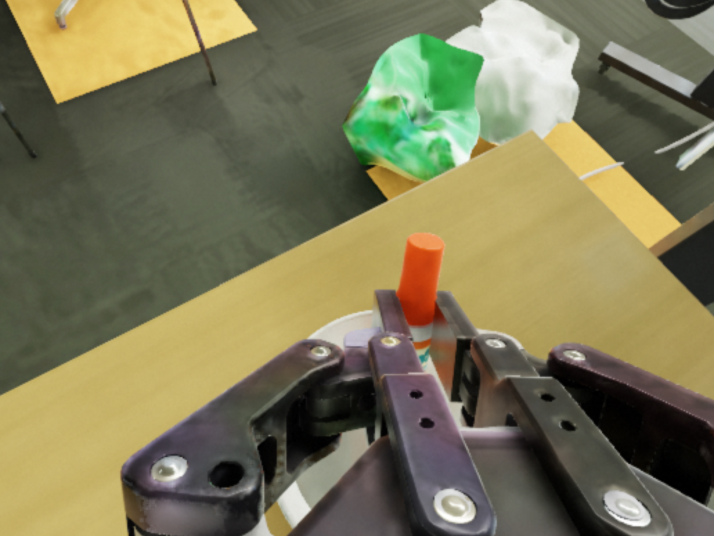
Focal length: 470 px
Between the green bag at (433, 99) and the point at (417, 229), the one that lies farther from the camera is the green bag at (433, 99).
From the lens, the point at (655, 456) is about 10.8 cm away.
From the viewpoint of this photo, the point at (705, 108) is 135.2 cm away.
Of the point at (570, 49) and the point at (543, 378), the camera is farther from the point at (570, 49).
The point at (705, 108) and the green bag at (433, 99) sit about 79.6 cm from each other.
The estimated distance from the point at (570, 49) to the point at (227, 341) is 135.6 cm.
The distance from the camera to the point at (619, 522) is 6.9 cm.
